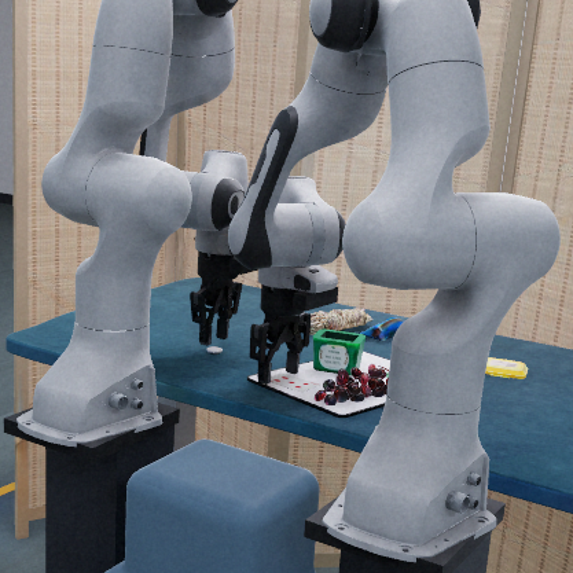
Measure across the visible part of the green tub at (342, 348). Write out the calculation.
True span: about 8.6 cm
Edges: (313, 349), (362, 355)
Span in the image = sqrt((362 - 313)^2 + (355 - 349)^2) = 49 px
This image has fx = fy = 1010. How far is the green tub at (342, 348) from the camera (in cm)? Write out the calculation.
Distance = focal length * true span / span in the image = 1010 * 8.6 / 49 = 177.3 cm
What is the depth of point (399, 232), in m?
1.099
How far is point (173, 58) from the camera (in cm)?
156.0
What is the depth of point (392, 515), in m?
1.140
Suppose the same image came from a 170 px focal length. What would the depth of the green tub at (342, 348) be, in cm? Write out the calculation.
Distance = focal length * true span / span in the image = 170 * 8.6 / 49 = 29.8 cm
